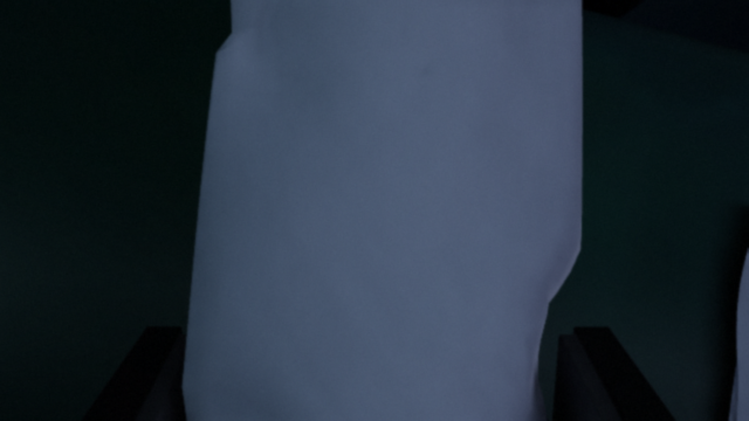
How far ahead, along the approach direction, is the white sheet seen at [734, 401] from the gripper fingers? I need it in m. About 0.088 m along the axis.
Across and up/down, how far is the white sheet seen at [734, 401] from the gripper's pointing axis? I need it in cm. It's 11.4 cm to the right and 5.5 cm down in the gripper's frame.
